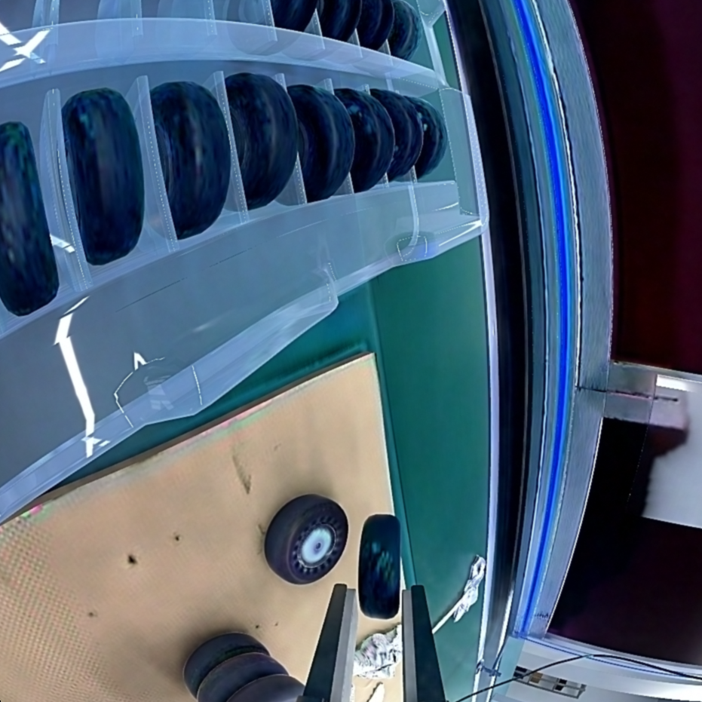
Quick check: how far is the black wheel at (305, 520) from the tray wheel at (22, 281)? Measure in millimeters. 128 millimeters.
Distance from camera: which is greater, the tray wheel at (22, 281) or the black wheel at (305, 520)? The black wheel.
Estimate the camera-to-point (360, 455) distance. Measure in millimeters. 182 millimeters.
